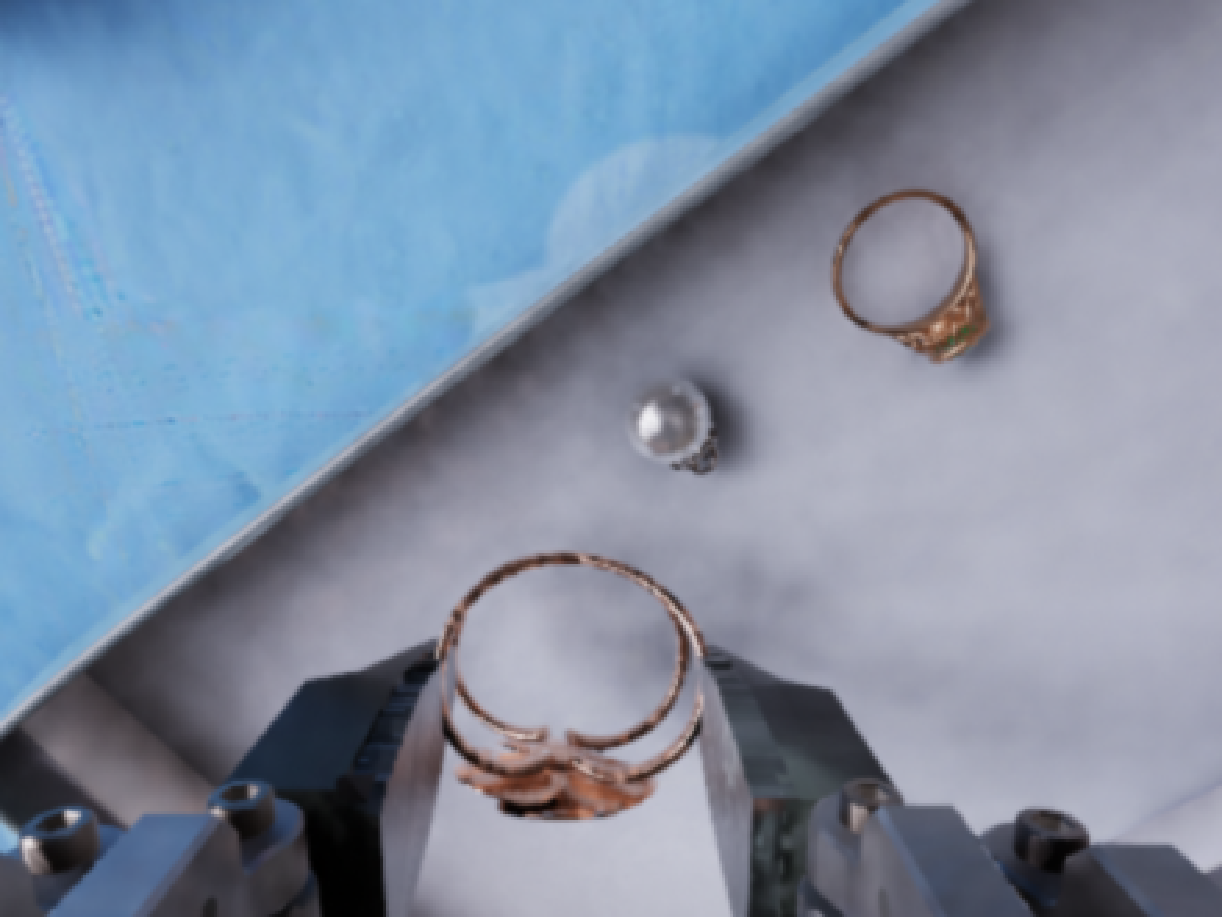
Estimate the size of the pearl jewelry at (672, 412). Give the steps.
True size ≈ 1.4 cm
Edge pixels: (672, 377), (672, 466)
Size in the image = 466 - 377 = 89 px
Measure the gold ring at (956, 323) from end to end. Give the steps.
True size ≈ 2.5 cm
Edge pixels: (891, 194), (920, 355)
Size in the image = sqrt((920 - 891)^2 + (355 - 194)^2) = 164 px
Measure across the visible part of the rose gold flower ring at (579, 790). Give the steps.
True size ≈ 3.9 cm
Edge pixels: (570, 550), (570, 819)
Size in the image = 819 - 550 = 269 px
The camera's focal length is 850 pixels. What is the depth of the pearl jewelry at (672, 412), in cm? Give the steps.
Distance = focal length * true size / size in the image = 850 * 1.4 / 89 = 13.4 cm
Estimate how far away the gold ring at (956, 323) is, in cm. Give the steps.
Distance = focal length * true size / size in the image = 850 * 2.5 / 164 = 13.0 cm
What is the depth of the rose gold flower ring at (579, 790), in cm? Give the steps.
Distance = focal length * true size / size in the image = 850 * 3.9 / 269 = 12.3 cm
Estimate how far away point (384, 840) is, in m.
0.08
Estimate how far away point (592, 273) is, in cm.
10.3
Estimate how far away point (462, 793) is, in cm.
17.9
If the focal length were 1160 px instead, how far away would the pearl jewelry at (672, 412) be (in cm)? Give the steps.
Distance = focal length * true size / size in the image = 1160 * 1.4 / 89 = 18.2 cm
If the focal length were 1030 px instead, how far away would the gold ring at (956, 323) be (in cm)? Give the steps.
Distance = focal length * true size / size in the image = 1030 * 2.5 / 164 = 15.7 cm
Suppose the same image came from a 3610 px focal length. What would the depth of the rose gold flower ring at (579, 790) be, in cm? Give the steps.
Distance = focal length * true size / size in the image = 3610 * 3.9 / 269 = 52.3 cm
